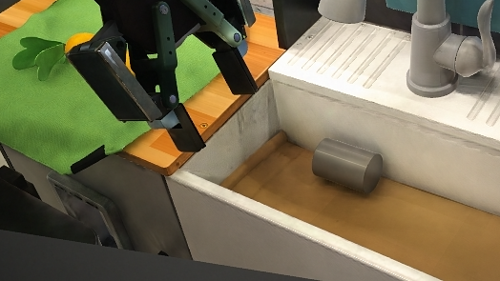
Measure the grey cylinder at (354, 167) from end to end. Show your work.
True size ≈ 7.2 cm
Edge pixels: (314, 154), (380, 176)
Size in the image = sqrt((380 - 314)^2 + (176 - 154)^2) = 70 px
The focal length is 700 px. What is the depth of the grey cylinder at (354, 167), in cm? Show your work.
Distance = focal length * true size / size in the image = 700 * 7.2 / 70 = 72.0 cm
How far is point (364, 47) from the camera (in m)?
0.750
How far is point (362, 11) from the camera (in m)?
0.559
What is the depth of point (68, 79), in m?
0.767
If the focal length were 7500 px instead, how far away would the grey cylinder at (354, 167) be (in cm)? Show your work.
Distance = focal length * true size / size in the image = 7500 * 7.2 / 70 = 771.4 cm
